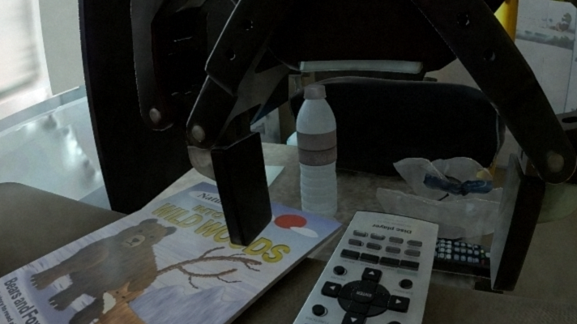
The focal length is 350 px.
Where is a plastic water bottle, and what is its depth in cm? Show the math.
Location: (319, 160)
Edge pixels: (298, 158), (336, 157)
Size in pixels = √((336 - 298)² + (158 - 157)²) = 38 px
Physical size ≈ 5.4 cm
Depth = focal length × physical size / size in pixels = 350 × 5.4 / 38 = 49.7 cm
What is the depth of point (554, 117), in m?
0.065
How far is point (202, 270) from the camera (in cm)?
19.9
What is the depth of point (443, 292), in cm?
20.4
